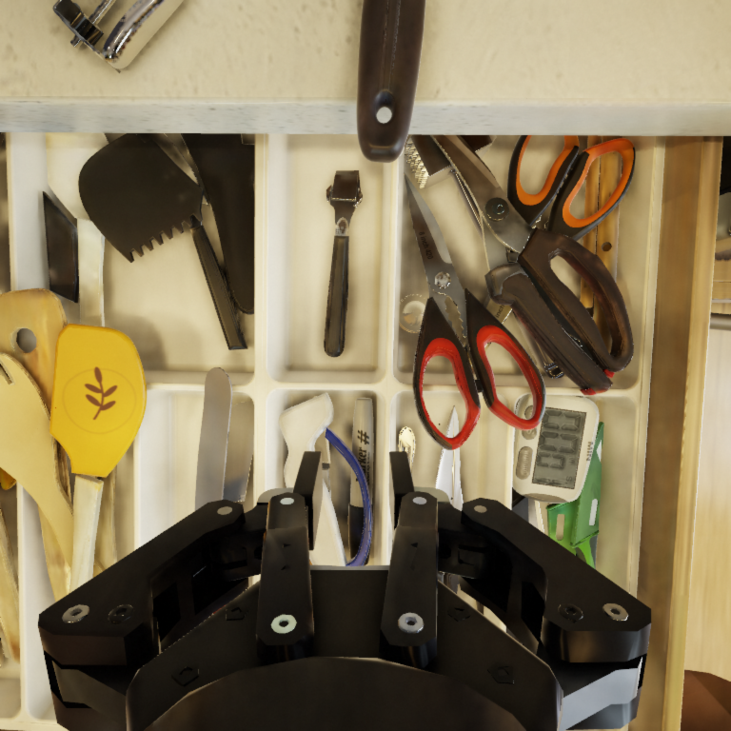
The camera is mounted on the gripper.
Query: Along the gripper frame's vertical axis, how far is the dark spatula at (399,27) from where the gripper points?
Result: 18.8cm up
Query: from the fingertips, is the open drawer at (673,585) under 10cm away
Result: No
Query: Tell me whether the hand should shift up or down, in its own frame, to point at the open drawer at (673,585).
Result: Down
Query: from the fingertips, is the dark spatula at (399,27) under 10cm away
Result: No
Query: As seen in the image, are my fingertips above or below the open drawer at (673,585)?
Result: Above
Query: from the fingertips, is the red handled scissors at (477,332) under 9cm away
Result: No
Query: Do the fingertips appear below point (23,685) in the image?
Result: No
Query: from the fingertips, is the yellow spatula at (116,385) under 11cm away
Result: No
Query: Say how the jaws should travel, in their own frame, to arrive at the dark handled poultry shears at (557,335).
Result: 13.8cm right, 2.9cm up and 15.3cm forward
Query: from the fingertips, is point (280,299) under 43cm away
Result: Yes
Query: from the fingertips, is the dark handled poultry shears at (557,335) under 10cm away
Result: No
